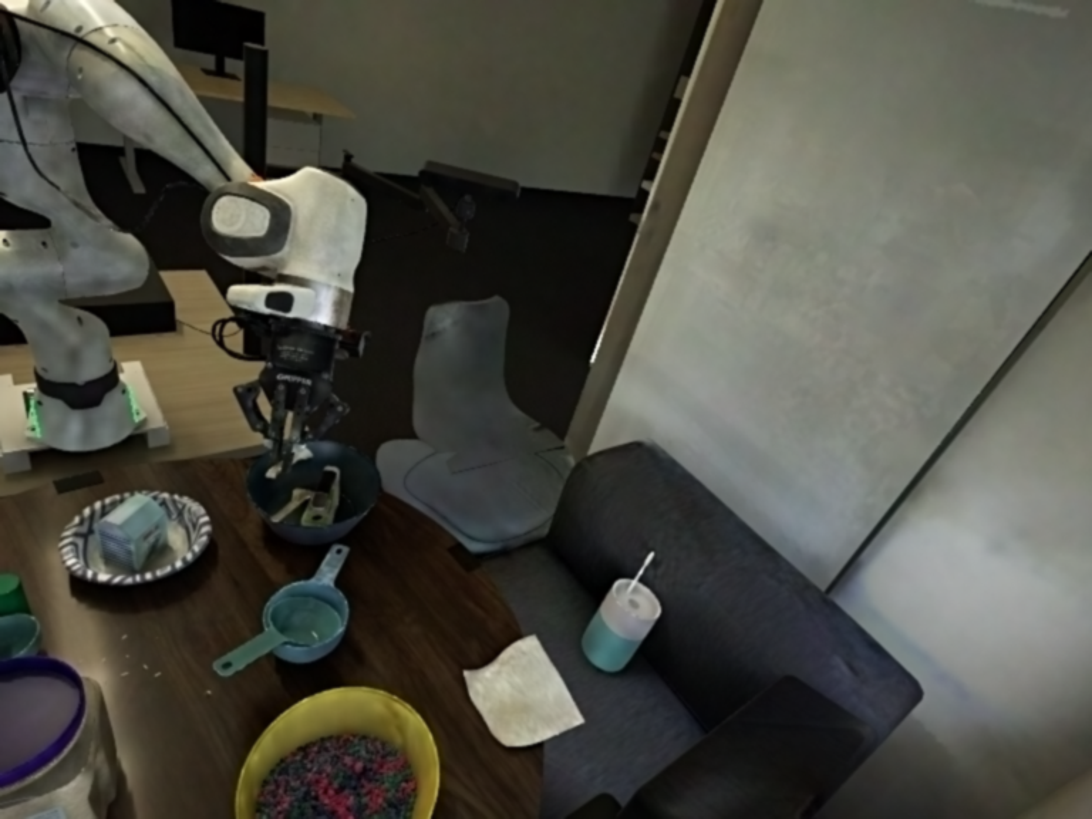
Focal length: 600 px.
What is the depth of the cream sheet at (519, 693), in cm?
68.8
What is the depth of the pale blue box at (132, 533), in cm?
74.5
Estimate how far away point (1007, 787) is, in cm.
140.0
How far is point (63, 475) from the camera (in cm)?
110.6
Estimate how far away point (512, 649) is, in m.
0.77
